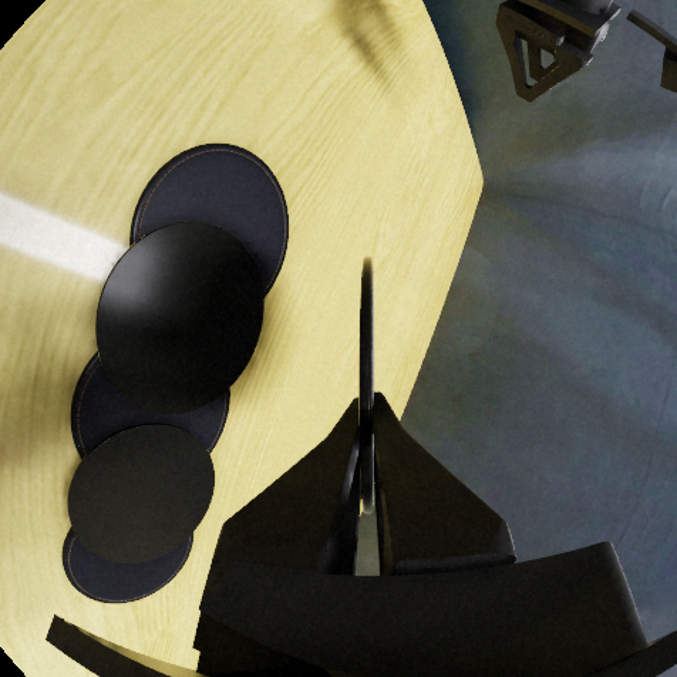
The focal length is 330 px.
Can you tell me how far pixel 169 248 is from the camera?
15.5cm

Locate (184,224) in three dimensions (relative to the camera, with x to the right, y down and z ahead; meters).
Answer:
(-0.084, -0.061, 0.157)

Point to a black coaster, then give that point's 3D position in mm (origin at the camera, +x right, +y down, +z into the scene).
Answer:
(236, 196), at (-63, -85, 183)

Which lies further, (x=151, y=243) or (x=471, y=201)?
(x=471, y=201)

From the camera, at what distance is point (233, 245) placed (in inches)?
7.38

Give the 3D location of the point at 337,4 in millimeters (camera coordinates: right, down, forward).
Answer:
(-12, -273, 173)

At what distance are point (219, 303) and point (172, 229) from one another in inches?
2.16

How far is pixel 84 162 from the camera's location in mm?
109

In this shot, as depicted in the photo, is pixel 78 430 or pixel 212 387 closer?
pixel 78 430

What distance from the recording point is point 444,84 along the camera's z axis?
13.27 inches

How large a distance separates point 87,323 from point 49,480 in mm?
93

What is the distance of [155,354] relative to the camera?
16.5 centimetres

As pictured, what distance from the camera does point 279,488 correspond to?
0.060 metres

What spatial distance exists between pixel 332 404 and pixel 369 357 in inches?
10.11

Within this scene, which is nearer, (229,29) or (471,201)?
(229,29)

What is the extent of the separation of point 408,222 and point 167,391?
312 mm

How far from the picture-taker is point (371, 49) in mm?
222

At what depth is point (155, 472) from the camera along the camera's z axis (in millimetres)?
177
